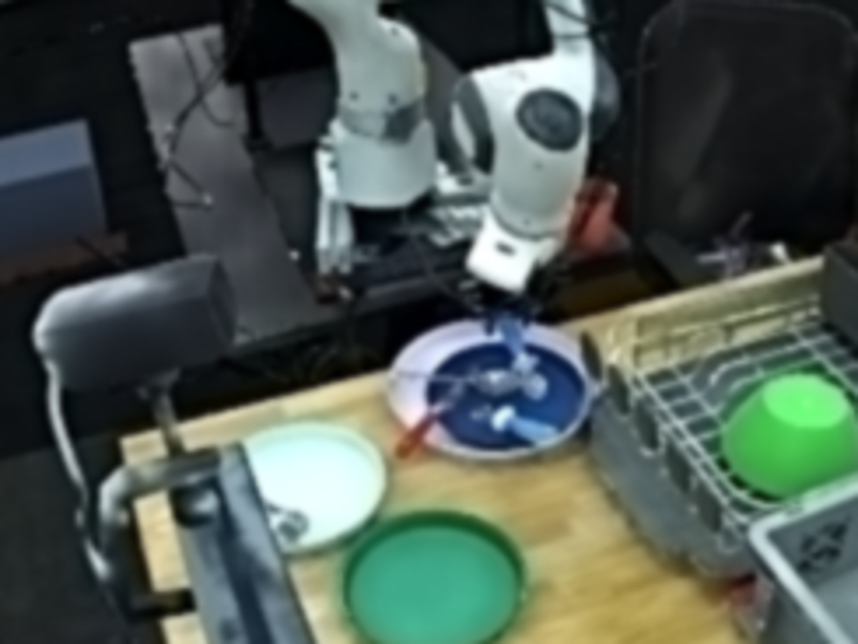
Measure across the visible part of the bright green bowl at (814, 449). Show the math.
Physical span ≈ 14.2 cm
Edge pixels: (725, 461), (853, 410)
Span in the image = √((853 - 725)² + (461 - 410)²) = 138 px
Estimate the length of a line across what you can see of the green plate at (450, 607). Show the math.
Physical span ≈ 18.6 cm
Edge pixels: (337, 586), (527, 586)
Span in the image = 527 - 337 = 190 px
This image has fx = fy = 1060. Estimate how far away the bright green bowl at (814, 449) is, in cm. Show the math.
Distance from the camera = focal length × physical span / span in the image = 1060 × 14.2 / 138 = 109.1 cm
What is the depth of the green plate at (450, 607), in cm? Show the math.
Distance from the camera = focal length × physical span / span in the image = 1060 × 18.6 / 190 = 103.8 cm
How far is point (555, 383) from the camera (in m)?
1.251
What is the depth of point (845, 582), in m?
1.014
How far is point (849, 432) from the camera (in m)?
1.042
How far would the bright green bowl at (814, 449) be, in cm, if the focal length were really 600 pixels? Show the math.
Distance from the camera = focal length × physical span / span in the image = 600 × 14.2 / 138 = 61.7 cm
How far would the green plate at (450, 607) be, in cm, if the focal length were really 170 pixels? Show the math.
Distance from the camera = focal length × physical span / span in the image = 170 × 18.6 / 190 = 16.6 cm
